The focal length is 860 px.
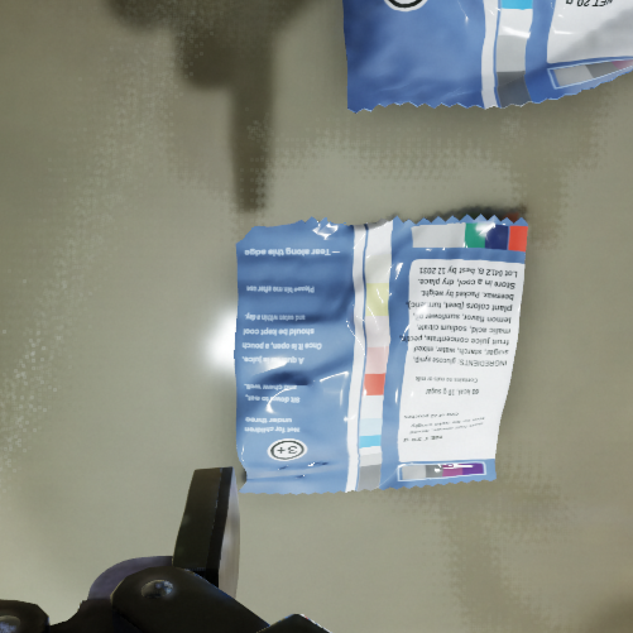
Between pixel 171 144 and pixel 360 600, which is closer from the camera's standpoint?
pixel 171 144

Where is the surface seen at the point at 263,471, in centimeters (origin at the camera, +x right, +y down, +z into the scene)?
(-1.4, 4.0, 22.0)

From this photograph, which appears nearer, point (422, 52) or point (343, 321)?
point (422, 52)

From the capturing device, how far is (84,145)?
184 mm

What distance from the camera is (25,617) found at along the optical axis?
0.105 m

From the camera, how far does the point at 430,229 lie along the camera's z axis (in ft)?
0.638

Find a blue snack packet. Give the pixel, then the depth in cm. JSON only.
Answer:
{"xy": [422, 355], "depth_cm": 20.1}

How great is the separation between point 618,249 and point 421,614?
0.129m

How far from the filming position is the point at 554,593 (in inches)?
10.18

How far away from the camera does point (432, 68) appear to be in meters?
0.161

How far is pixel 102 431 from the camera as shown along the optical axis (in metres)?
0.223

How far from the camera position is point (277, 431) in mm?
208

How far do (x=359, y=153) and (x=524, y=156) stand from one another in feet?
0.119

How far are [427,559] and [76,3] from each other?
0.571 feet

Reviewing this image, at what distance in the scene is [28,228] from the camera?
0.635ft

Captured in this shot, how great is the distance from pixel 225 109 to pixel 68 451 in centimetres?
10.2

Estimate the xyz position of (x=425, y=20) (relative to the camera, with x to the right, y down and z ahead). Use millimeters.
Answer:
(20, -55, 160)

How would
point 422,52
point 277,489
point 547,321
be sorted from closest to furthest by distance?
point 422,52 < point 547,321 < point 277,489
